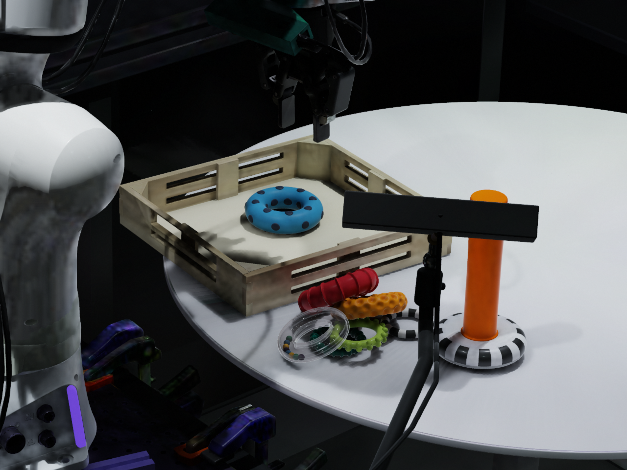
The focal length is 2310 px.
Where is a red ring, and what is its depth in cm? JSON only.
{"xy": [364, 283], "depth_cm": 259.6}
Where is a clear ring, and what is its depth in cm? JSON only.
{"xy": [308, 323], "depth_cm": 258.0}
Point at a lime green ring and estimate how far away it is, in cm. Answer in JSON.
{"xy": [374, 326], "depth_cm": 258.5}
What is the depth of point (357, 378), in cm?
252.7
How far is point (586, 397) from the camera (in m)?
2.506
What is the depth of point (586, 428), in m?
2.449
